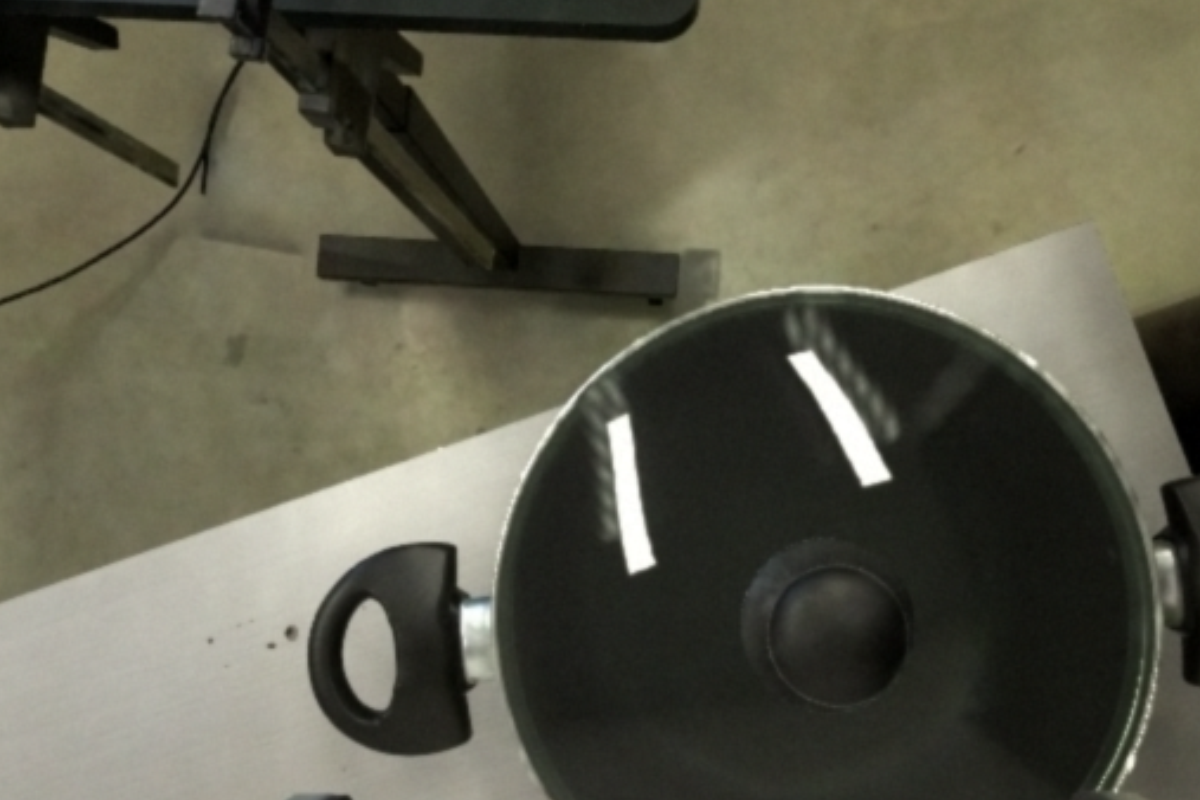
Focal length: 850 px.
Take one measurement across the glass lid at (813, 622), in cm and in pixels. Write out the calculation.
Physical span: about 24.6 cm
Edge pixels: (490, 622), (1162, 622)
Apparent span = 1162 - 490 = 672 px
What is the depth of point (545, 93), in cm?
138.1
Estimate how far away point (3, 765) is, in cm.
43.7
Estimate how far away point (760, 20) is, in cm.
137.4
